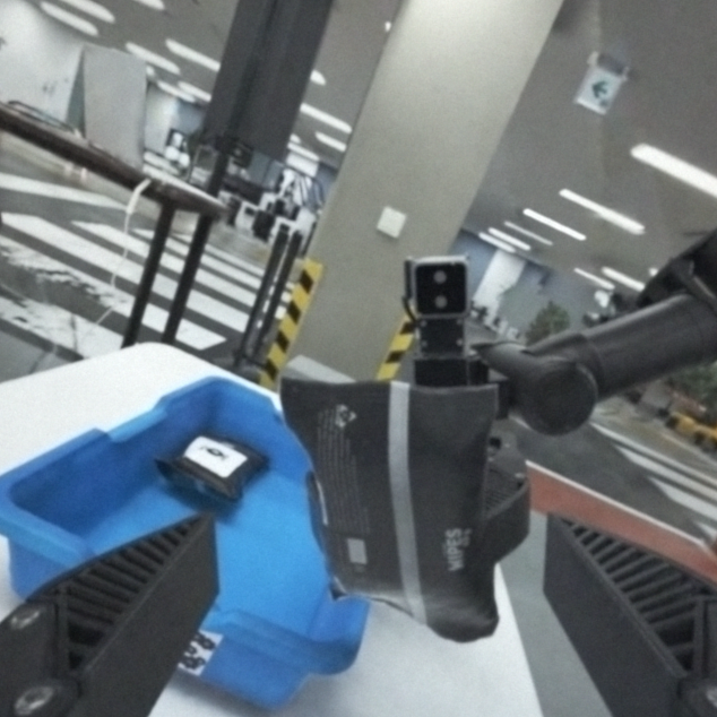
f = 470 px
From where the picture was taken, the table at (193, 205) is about 55.0 inches away.
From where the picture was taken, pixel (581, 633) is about 4.2 inches away.
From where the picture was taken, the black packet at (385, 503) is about 7.2 inches away.
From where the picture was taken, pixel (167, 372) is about 27.7 inches away.
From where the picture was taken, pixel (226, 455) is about 18.8 inches away.
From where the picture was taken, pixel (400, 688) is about 13.6 inches away.
